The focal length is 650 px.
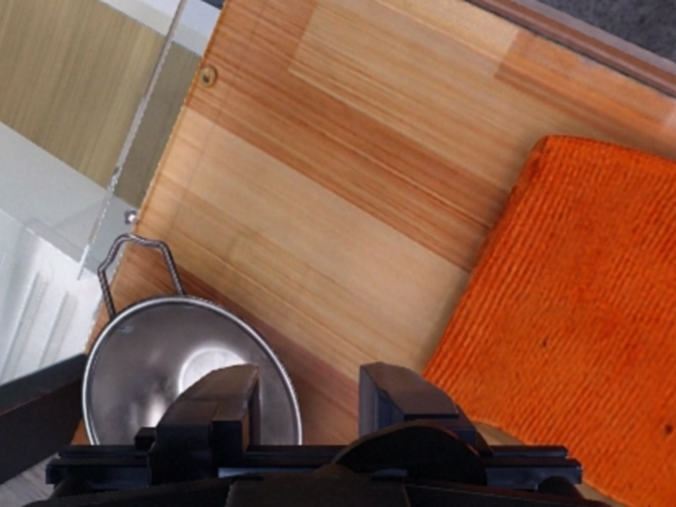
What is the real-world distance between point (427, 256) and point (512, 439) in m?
0.072

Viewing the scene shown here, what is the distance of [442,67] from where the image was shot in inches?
8.95

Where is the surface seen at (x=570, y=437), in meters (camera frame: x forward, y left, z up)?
(0.219, -0.077, -0.061)

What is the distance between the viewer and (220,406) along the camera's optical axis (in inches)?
5.13

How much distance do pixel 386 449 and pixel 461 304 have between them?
0.371ft

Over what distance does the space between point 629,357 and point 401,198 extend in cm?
9.1

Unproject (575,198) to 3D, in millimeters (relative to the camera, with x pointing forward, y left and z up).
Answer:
(205, -73, 17)

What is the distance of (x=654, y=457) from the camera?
212 millimetres

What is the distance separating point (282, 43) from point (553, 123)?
0.101 m

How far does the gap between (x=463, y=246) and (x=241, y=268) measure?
0.291 feet

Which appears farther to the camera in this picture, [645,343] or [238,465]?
[645,343]

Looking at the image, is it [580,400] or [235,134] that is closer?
[580,400]

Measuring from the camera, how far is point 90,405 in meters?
0.260

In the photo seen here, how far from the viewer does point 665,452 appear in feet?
0.690

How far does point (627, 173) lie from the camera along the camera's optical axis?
0.199m

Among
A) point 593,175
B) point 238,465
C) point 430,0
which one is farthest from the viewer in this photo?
point 430,0

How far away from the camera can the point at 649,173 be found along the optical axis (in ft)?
0.648

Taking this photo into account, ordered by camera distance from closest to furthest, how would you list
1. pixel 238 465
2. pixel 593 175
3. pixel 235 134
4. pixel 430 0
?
pixel 238 465 < pixel 593 175 < pixel 430 0 < pixel 235 134

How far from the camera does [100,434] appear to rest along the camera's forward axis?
26.2cm

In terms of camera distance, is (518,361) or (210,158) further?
(210,158)

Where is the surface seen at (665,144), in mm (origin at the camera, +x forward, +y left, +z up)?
(209, -101, 34)

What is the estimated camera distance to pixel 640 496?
8.40 inches
